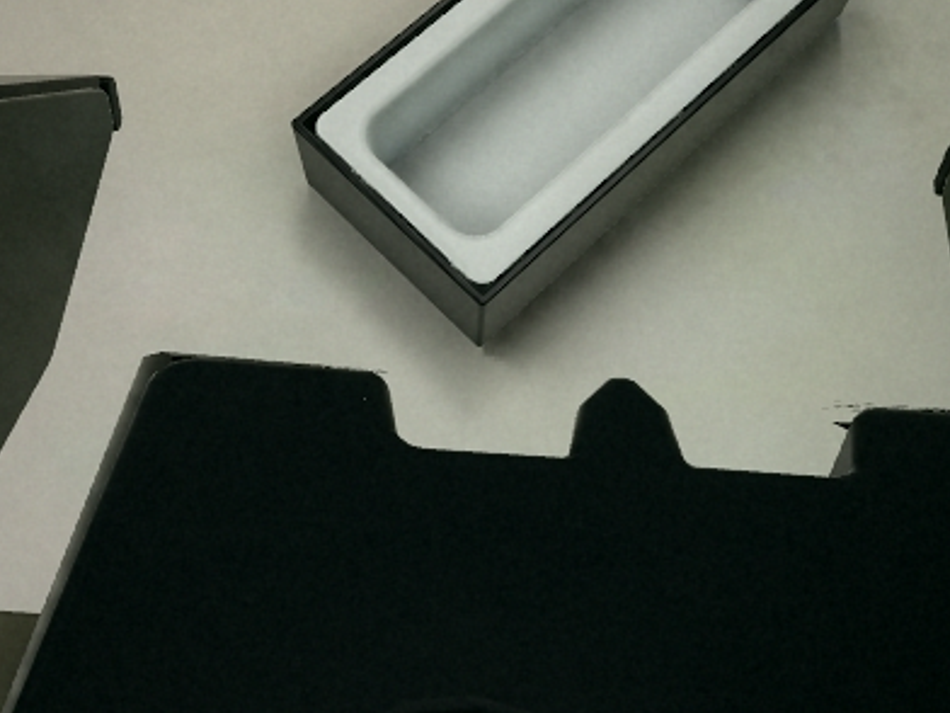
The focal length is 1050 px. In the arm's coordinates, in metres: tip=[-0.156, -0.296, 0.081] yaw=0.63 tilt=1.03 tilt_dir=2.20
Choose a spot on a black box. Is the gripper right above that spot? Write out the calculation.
Black box: at (648, 32)
Where the gripper would land: (502, 357)
Offset right in the picture: about 0.025 m
Offset up in the picture: about 0.068 m
Picture right, in the arm's axes = (cos(yaw), sin(yaw)) = (cos(0.63), sin(0.63)) = (0.808, 0.589)
Picture up, in the arm's axes = (-sin(yaw), cos(yaw)) = (-0.589, 0.808)
Move = offset right * picture right + offset up * picture up = 0.025 * (0.808, 0.589) + 0.068 * (-0.589, 0.808) = (-0.020, 0.070) m
New position = tip + move = (-0.156, -0.296) + (-0.020, 0.070) = (-0.176, -0.226) m
Distance to move = sqrt((-0.020)^2 + 0.070^2) = 0.073 m
Lined up (within 0.02 m)? 0.073 >= 0.02, so no
